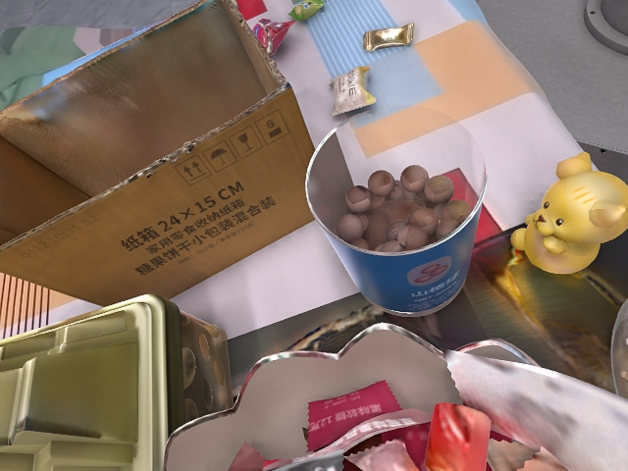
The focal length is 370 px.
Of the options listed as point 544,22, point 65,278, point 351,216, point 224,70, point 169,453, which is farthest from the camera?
point 544,22

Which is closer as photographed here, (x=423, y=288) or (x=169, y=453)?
(x=169, y=453)

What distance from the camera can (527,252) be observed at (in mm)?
293

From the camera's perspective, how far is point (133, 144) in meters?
0.384

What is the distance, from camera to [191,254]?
0.329m

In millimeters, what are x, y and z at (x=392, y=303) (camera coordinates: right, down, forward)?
(58, 51, 273)

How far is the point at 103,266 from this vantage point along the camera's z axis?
292 mm

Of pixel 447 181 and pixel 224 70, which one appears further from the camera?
pixel 224 70

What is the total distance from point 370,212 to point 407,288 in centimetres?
7.2

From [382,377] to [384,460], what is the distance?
0.150 ft

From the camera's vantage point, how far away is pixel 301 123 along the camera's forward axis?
0.262 metres

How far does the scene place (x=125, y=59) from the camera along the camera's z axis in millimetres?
318

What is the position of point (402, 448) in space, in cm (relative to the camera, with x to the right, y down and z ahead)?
(4.6, 11.0, 19.0)

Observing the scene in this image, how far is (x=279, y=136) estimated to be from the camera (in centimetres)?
26.3

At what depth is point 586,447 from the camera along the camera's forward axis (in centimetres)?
15.7

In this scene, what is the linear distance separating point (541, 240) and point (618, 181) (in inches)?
2.42

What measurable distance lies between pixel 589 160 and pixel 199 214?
286 mm
